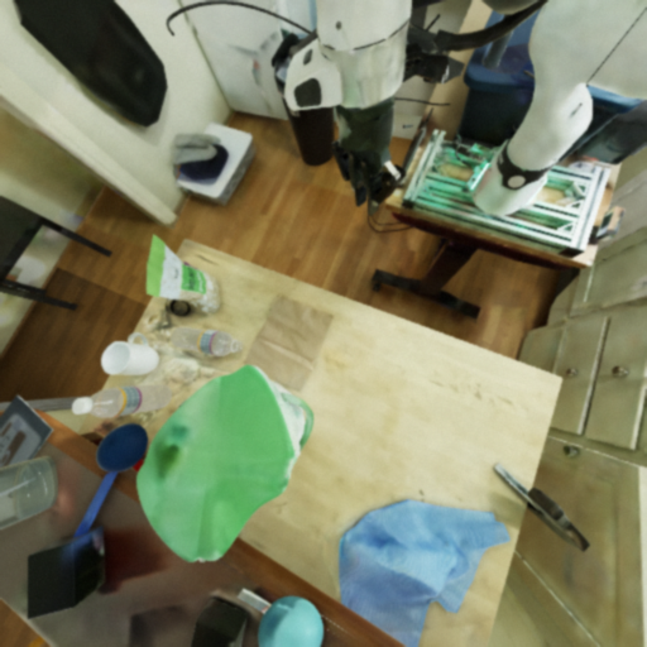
depth to the blue cloth at (426,550): 459mm
the water bottle at (125,401) depth estimate: 506mm
estimated depth of the clear bottle at (193,338): 597mm
the kitchen drawer at (581,345) camera distance: 943mm
